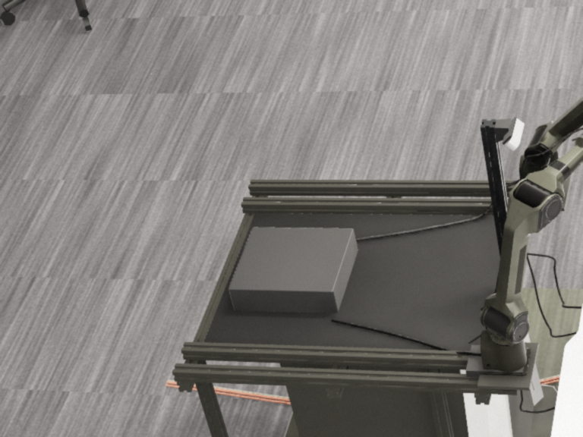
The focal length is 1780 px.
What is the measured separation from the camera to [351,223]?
174.48 inches

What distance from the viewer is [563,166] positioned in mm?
3692

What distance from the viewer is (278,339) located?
414.8cm

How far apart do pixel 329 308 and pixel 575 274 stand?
1300 mm

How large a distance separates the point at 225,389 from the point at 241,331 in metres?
0.964

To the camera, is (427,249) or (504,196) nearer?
(504,196)

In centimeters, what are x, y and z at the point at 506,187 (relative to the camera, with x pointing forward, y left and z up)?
(433.4, -52.5, 7.7)

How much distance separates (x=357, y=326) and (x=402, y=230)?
0.355 meters

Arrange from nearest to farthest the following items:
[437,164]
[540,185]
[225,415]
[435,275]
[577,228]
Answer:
[540,185], [435,275], [225,415], [577,228], [437,164]

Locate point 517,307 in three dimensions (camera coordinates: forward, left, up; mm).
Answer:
(3754, -477, -189)

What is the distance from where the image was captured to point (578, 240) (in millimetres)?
5354

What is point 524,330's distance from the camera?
378.1 cm

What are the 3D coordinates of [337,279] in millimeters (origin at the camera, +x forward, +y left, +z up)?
(4172, -108, -144)

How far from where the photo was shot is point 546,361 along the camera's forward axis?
497.9 cm

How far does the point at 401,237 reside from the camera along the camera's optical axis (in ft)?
14.277

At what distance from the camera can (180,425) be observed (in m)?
5.057

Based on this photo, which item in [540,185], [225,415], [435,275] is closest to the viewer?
[540,185]

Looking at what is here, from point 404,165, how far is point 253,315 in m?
1.692

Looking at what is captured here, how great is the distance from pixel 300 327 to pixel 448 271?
37.8cm

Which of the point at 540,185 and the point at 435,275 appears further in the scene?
the point at 435,275

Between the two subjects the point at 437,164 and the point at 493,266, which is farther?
the point at 437,164

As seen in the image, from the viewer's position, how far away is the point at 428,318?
4.107 meters

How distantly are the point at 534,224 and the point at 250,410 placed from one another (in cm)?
161.0
